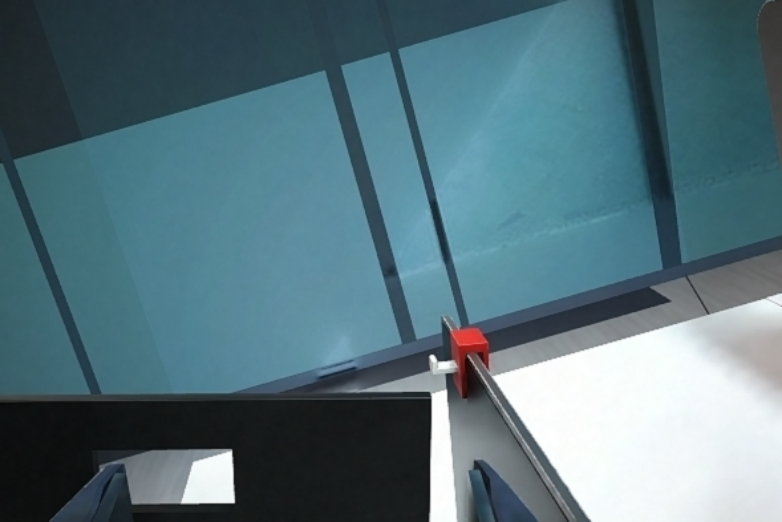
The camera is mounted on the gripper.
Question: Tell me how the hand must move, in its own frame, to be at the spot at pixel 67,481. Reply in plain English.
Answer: The hand-frame displacement from the fingertips to the spot at pixel 67,481 is 4.7 cm to the left, 2.8 cm down and 3.5 cm forward.

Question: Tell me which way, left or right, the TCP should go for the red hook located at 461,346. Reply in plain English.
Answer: Relative to the end effector, the red hook located at 461,346 falls on the right.

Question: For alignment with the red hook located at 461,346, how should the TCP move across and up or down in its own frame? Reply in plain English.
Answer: To line the gripper up with the red hook located at 461,346 in its own frame, it should move 6.1 cm to the right and 14.7 cm down.

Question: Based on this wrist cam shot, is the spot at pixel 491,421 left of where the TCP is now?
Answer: no

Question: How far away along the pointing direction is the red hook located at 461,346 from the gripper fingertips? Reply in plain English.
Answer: The axial distance from the jaws to the red hook located at 461,346 is 25.6 cm.

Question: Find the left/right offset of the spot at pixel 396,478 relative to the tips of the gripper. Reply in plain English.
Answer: With respect to the gripper tips, the lateral displacement of the spot at pixel 396,478 is 1.5 cm to the right.

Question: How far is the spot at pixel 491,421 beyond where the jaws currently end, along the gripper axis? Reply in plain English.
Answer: Measured along the approach axis, the fingertips are short of the spot at pixel 491,421 by 20.4 cm.

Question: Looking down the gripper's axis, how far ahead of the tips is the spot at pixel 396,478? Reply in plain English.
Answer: Looking down the gripper's axis, the fingertips are behind the spot at pixel 396,478 by 3.5 cm.

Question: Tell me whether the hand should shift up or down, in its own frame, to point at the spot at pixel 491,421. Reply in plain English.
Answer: In the end effector's frame, pointing straight at the spot at pixel 491,421 requires the gripper to move down.

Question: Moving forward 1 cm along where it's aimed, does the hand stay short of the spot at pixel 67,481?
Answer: yes

